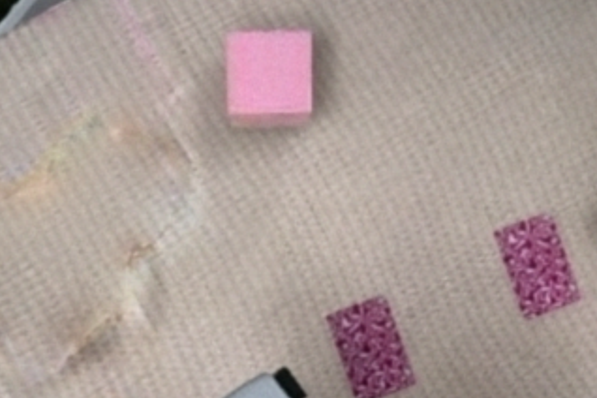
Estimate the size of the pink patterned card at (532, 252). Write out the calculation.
Real size ~ 8.7 cm
Endpoints: (521, 221), (553, 309)
Apparent size = sqrt((553 - 521)**2 + (309 - 221)**2) = 94 px
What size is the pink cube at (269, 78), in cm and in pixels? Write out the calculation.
Real size ~ 7.0 cm
Endpoints: (227, 78), (311, 78)
Apparent size = 311 - 227 = 84 px
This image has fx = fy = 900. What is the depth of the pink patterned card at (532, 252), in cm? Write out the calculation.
Distance from the camera = focal length * real size / apparent size = 900 * 8.7 / 94 = 83.3 cm
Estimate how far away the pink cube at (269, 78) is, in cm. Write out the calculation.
Distance from the camera = focal length * real size / apparent size = 900 * 7.0 / 84 = 75.0 cm
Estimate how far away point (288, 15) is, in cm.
82.0
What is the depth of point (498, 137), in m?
0.83
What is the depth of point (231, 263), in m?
0.81
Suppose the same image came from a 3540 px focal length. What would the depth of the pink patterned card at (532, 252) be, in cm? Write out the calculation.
Distance from the camera = focal length * real size / apparent size = 3540 * 8.7 / 94 = 327.6 cm
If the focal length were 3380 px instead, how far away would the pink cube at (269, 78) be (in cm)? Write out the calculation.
Distance from the camera = focal length * real size / apparent size = 3380 * 7.0 / 84 = 281.7 cm
